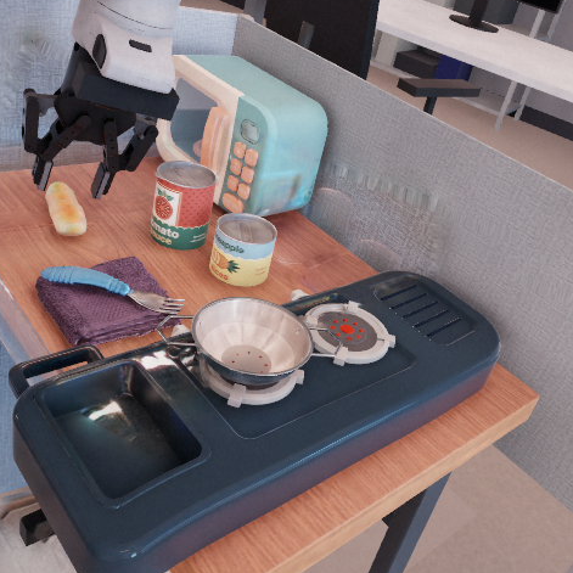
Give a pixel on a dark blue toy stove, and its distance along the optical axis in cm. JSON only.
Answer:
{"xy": [106, 434], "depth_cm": 50.0}

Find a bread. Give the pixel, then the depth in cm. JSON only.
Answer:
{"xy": [55, 196], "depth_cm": 75.1}

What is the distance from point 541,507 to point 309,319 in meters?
1.17

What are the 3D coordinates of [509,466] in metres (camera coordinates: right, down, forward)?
(0.541, 0.437, 1.601)

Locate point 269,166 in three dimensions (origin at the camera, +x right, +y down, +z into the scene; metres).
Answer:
(-0.020, -0.142, 0.776)

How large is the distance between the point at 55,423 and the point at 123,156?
36.9 cm

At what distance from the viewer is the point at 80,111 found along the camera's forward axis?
0.67m

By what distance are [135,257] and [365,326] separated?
9.93 inches

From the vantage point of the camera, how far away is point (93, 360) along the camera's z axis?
525 millimetres

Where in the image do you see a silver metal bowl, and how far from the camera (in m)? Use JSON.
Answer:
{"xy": [222, 319], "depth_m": 0.562}

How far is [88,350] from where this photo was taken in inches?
20.93

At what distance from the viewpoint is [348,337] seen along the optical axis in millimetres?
600

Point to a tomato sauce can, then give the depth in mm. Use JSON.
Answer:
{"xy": [184, 197], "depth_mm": 714}

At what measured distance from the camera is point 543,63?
2.14 metres

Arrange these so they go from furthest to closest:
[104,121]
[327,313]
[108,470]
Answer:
[104,121], [327,313], [108,470]

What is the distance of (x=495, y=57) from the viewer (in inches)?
80.51

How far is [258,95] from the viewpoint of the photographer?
78.6 centimetres

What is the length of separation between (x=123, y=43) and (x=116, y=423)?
32.9 cm

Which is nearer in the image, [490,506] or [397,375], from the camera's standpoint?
[397,375]

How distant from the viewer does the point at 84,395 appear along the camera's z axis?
0.51 m

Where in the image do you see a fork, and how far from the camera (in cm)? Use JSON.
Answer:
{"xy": [73, 271], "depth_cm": 63.0}

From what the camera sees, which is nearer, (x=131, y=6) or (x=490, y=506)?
(x=131, y=6)
